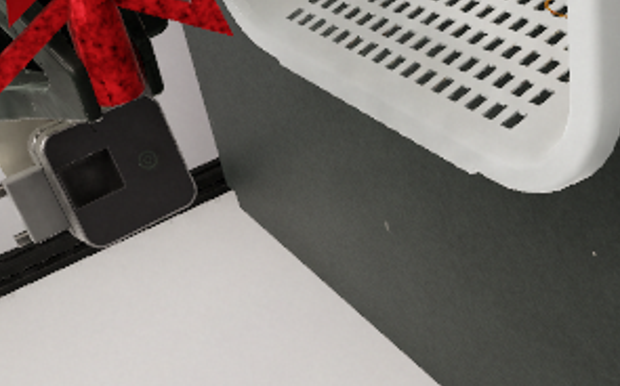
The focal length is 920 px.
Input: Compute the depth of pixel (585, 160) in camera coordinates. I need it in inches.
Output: 11 in
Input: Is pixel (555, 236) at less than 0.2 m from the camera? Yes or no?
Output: no
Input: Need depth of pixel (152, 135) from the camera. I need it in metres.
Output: 0.31 m
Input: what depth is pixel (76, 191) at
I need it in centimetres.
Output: 31 cm
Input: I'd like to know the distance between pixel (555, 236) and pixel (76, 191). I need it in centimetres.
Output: 28 cm
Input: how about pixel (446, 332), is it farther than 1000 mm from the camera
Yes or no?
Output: no
